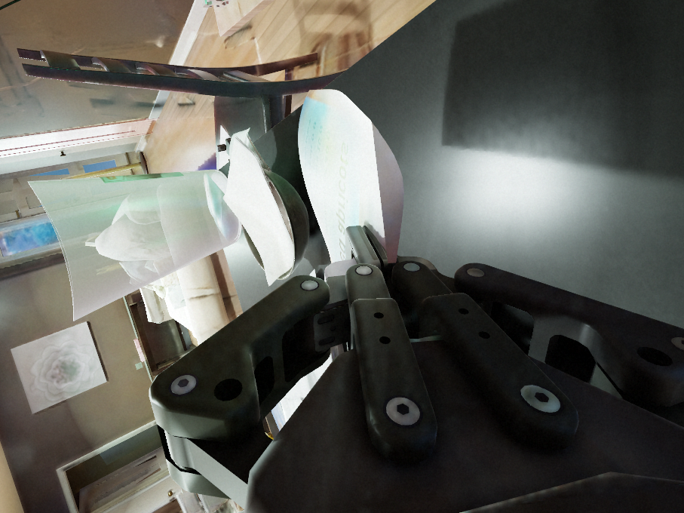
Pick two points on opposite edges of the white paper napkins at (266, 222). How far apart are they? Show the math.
Actual span ≈ 19.9 cm
Endpoints: (229, 148), (289, 269)
Apparent span = √((289 - 229)² + (269 - 148)²) = 135 px
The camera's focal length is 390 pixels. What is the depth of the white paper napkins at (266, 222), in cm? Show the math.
Depth = focal length · actual span / apparent span = 390 · 19.9 / 135 = 57.5 cm
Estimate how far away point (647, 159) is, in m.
0.229
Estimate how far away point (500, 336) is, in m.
0.088
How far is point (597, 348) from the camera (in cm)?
9.5
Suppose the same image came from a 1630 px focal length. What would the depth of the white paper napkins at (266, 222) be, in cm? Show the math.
Depth = focal length · actual span / apparent span = 1630 · 19.9 / 135 = 240.3 cm
